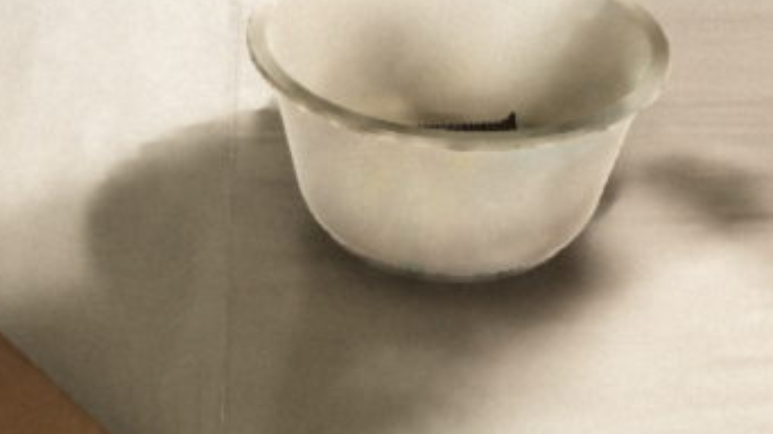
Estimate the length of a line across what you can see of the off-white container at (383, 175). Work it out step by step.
Actual size ≈ 7.1 cm
Edge pixels: (282, 114), (637, 114)
Size in the image = 637 − 282 = 355 px
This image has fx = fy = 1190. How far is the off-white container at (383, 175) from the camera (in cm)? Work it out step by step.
Depth = focal length × actual size ÷ size in the image = 1190 × 7.1 ÷ 355 = 23.8 cm
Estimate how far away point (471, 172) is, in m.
0.23
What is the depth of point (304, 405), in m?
0.22
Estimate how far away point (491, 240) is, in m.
0.24
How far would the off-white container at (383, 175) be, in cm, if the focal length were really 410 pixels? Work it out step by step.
Depth = focal length × actual size ÷ size in the image = 410 × 7.1 ÷ 355 = 8.2 cm
